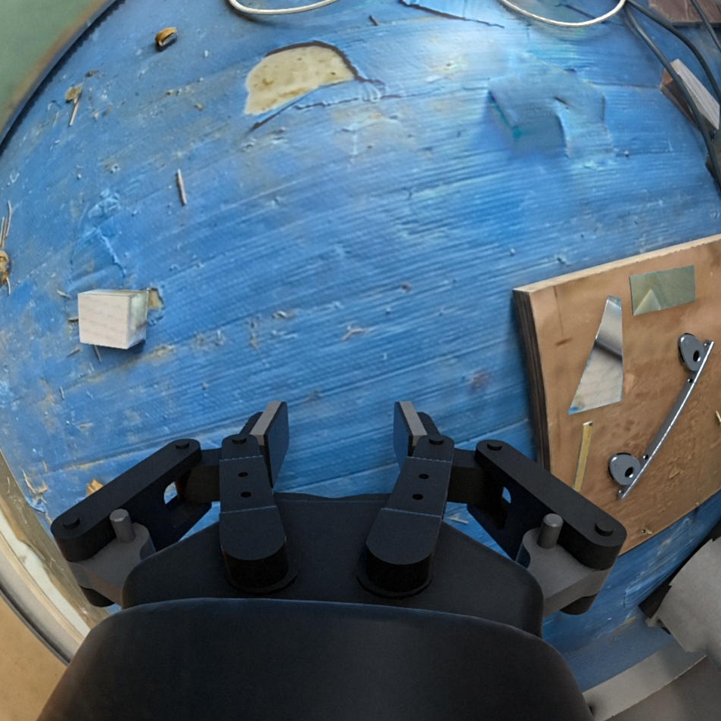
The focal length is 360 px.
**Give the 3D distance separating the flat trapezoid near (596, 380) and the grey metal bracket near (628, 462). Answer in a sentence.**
A string stretched from the flat trapezoid near (596, 380) to the grey metal bracket near (628, 462) would measure 74 mm.

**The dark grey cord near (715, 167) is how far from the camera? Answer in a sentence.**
The dark grey cord near (715, 167) appears at a camera distance of 160 mm.

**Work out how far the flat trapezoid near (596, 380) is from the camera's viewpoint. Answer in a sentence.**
The distance between the lens and the flat trapezoid near (596, 380) is 184 mm.

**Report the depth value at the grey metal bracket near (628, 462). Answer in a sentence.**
The distance between the lens and the grey metal bracket near (628, 462) is 195 mm.

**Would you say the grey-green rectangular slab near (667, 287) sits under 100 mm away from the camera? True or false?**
false

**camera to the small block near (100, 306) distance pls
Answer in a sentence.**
The estimated depth of the small block near (100, 306) from the camera is 173 mm.

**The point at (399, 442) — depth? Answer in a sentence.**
The range from the camera to the point at (399, 442) is 142 mm.

